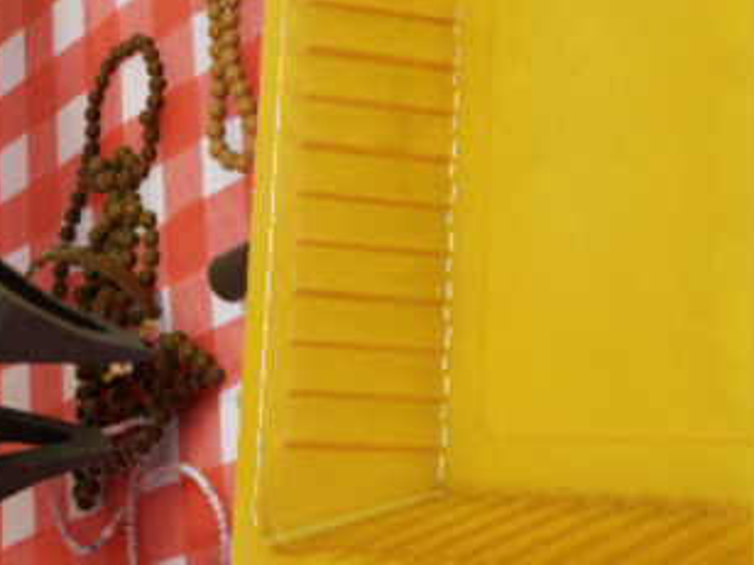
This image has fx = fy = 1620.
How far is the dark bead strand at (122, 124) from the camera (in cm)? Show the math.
Actual size: about 6.6 cm
Edges: (113, 190), (135, 34)
Apparent size = sqrt((135 - 113)^2 + (190 - 34)^2) = 158 px
Distance = focal length * actual size / apparent size = 1620 * 6.6 / 158 = 67.7 cm
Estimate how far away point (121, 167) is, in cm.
66.9
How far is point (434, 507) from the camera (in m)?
0.476
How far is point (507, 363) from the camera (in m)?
0.480
